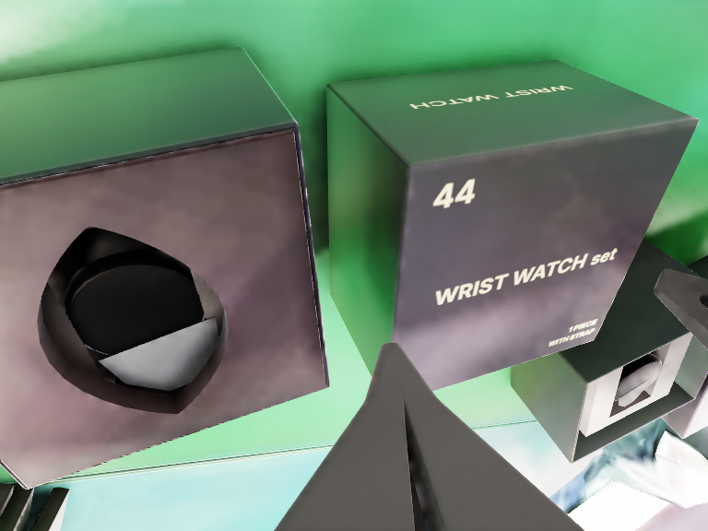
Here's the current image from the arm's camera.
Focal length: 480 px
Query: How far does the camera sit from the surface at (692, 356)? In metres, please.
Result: That's 0.291 metres.
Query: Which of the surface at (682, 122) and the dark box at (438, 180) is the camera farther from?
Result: The surface at (682, 122) is farther.
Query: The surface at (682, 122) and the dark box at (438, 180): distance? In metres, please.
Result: Somewhere around 0.082 metres.
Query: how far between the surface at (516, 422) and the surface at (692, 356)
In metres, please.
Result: 0.141 metres or so.
